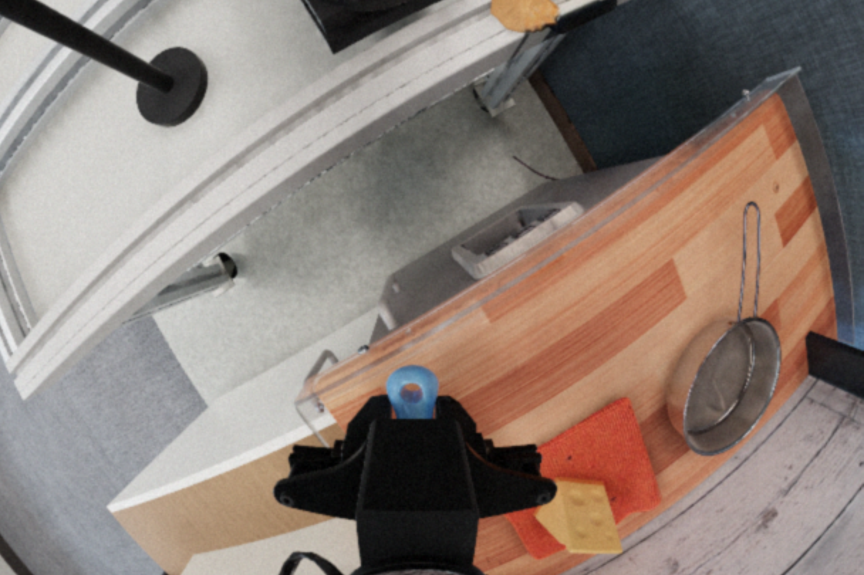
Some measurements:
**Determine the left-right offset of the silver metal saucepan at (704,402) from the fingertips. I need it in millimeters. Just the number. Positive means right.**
209

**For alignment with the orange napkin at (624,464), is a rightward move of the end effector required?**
Yes.

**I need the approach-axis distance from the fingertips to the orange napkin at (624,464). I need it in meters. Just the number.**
0.017

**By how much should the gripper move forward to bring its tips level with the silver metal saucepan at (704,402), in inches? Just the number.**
1.0

